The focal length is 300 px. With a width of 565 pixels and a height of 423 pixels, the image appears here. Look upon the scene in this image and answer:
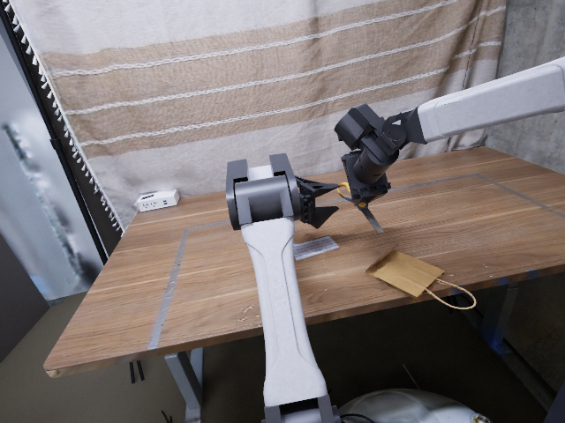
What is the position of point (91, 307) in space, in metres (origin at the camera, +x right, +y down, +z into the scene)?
(-0.453, 0.227, 0.720)

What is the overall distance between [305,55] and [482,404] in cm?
148.3

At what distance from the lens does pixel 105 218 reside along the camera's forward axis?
1.291 metres

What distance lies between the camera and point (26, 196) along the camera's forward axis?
5.882 ft

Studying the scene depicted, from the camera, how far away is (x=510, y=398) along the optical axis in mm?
1194

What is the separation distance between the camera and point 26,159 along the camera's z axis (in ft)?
5.618

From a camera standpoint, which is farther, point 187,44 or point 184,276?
point 187,44

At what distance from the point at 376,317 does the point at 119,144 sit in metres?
1.452

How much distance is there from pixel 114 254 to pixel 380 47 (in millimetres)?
1132

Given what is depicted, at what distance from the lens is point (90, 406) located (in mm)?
1392

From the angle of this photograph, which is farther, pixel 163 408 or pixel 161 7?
pixel 163 408

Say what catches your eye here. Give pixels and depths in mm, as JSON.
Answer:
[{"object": "white rectangular packet", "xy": [325, 244], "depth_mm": 819}, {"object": "scissors", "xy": [370, 217], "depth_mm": 672}, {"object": "white box", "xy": [170, 196], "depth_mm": 1150}, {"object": "brown paper bag", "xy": [422, 278], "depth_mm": 653}]

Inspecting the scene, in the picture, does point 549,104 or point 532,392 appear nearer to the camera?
point 549,104

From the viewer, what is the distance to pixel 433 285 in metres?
0.644

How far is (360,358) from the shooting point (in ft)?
4.682

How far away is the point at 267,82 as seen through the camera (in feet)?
3.532

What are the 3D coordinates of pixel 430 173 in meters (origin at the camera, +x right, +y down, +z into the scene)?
(0.556, -0.144, 1.141)

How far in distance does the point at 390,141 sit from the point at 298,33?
73.0 centimetres
